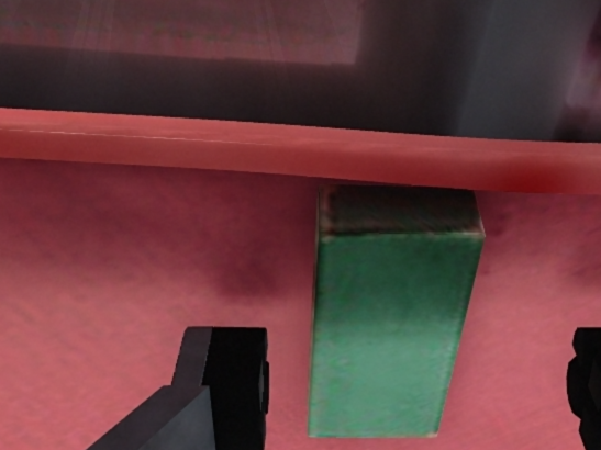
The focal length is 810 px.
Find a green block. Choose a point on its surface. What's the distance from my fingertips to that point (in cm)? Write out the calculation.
Where the fingertips would meet: at (418, 349), depth ≈ 15.3 cm
Green block: at (414, 288), depth ≈ 14.7 cm
Forward = object depth - fingertip depth = 14.7 - 15.3 = -0.6 cm
Right of the fingertips ≈ -0.1 cm
Down from the fingertips ≈ -1.2 cm
Distance = √(forward² + right² + down²) = √((-0.6)² + (-0.1)² + (-1.2)²) = 1.3 cm
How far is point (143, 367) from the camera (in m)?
0.181
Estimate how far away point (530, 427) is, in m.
0.200
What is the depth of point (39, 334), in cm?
17.2
